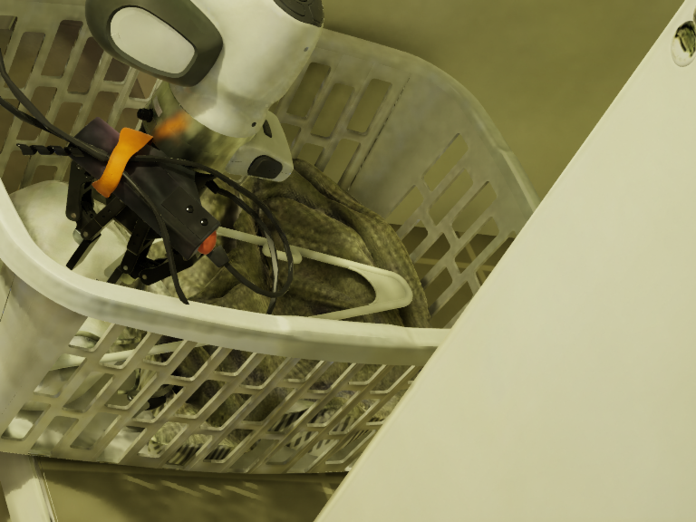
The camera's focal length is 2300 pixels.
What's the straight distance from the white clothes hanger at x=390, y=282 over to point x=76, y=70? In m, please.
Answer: 0.46 m
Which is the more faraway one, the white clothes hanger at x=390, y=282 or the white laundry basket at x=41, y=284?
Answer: the white clothes hanger
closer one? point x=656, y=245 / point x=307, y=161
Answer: point x=656, y=245
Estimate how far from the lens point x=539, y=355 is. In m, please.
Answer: 1.48 m
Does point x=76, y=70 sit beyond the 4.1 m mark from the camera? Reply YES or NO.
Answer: NO
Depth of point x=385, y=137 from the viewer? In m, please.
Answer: 2.28 m
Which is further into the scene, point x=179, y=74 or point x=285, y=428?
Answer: point x=285, y=428
